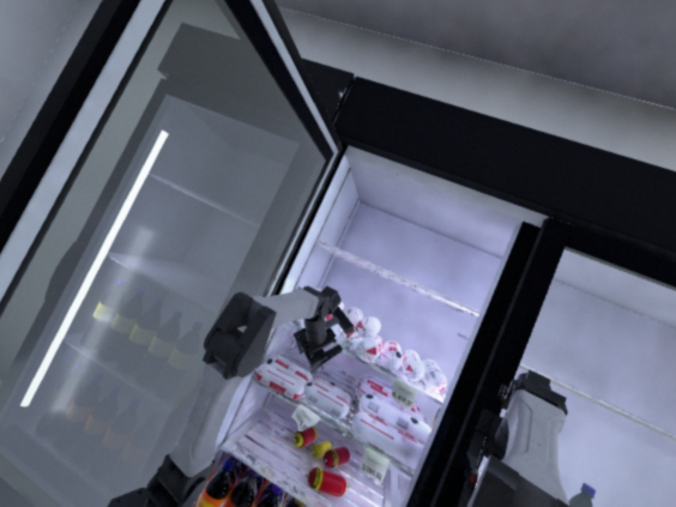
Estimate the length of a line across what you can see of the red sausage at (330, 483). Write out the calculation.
True size ≈ 16.7 cm
Edge pixels: (305, 475), (348, 489)
Size in pixels = √((348 − 305)² + (489 − 475)²) = 45 px
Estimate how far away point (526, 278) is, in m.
0.852
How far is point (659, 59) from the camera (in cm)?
129.7
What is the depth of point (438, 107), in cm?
96.8
